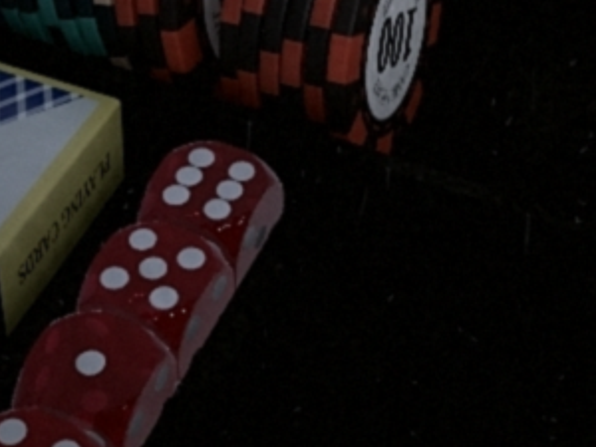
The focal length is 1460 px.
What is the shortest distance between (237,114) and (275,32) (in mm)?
14

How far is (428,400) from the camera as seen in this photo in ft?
0.640

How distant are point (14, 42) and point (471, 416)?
0.088m

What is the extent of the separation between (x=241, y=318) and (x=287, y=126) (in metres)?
0.031

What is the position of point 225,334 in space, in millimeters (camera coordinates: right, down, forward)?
(-9, 15, 191)

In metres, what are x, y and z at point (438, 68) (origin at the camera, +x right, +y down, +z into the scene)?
(0.023, -0.025, 0.237)

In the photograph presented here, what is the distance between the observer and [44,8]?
217 millimetres

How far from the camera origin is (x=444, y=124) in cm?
23.4

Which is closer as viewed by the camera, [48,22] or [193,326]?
[193,326]

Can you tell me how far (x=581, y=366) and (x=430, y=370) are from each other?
0.068 feet

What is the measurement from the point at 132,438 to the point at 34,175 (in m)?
0.041

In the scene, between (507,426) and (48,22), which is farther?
(48,22)

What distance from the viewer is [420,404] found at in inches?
7.66

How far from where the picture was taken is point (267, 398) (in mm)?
195

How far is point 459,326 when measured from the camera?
0.666 ft

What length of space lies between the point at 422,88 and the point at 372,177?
0.111ft

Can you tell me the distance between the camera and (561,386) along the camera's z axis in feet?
0.645

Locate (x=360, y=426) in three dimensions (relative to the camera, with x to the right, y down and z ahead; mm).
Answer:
(8, 27, 192)

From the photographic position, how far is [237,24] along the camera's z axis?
0.205 m

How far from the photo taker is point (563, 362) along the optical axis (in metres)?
0.199
